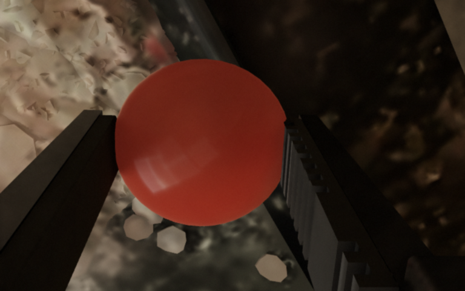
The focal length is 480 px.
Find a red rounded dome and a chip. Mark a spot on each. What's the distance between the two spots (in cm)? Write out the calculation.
Red rounded dome: pixel (175, 146), depth ≈ 8.5 cm
Chip: pixel (131, 226), depth ≈ 20.0 cm
Offset across the image ≈ 4.6 cm
Depth offset = 20.0 − 8.5 = 11.5 cm
Straight-line distance = √(offset across the image² + depth offset²) = √(4.6² + 11.5²) = 12.4 cm
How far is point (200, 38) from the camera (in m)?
0.17
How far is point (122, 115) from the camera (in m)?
0.09
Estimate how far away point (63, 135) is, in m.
0.08
